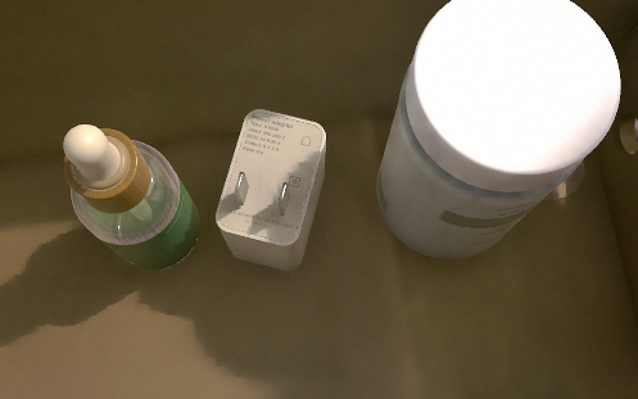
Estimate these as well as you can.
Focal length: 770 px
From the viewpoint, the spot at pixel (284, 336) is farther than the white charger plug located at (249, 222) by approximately 3.5 cm.
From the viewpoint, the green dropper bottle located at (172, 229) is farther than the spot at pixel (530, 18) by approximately 5.0 cm.
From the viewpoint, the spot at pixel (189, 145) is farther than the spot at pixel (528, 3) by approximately 9.6 cm.
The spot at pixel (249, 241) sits 23.2 cm from the camera.
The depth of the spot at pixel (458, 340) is 26.3 cm.
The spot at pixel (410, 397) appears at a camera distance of 25.7 cm.
